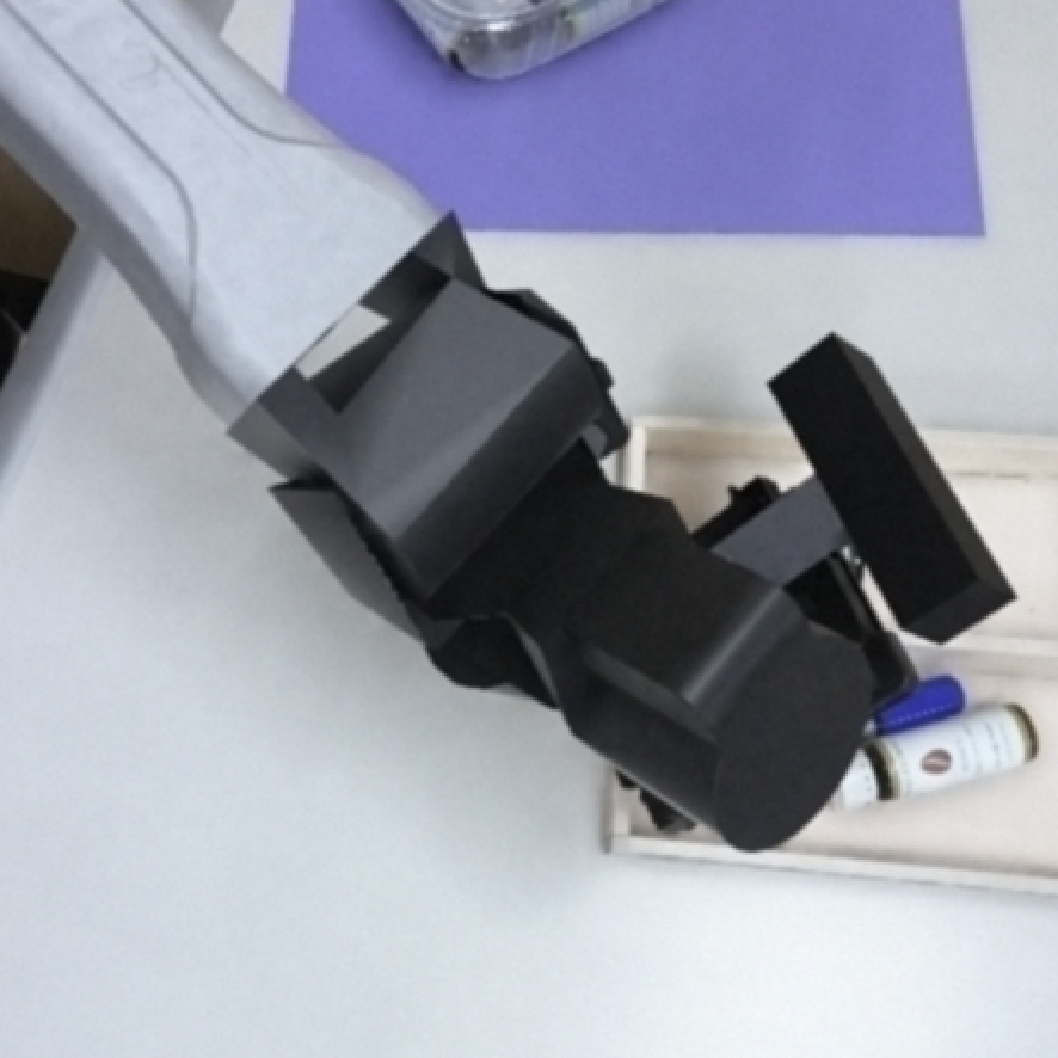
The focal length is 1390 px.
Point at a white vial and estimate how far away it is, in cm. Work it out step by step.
Pixel: (892, 765)
Opposite edges: (874, 772), (1033, 728)
Size in the image = √((1033 − 874)² + (772 − 728)²) = 165 px
Physical size ≈ 6.4 cm
Distance from the camera = focal length × physical size / size in the image = 1390 × 6.4 / 165 = 53.9 cm
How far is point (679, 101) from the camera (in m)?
0.67
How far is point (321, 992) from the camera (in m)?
0.53
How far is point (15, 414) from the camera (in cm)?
63.0
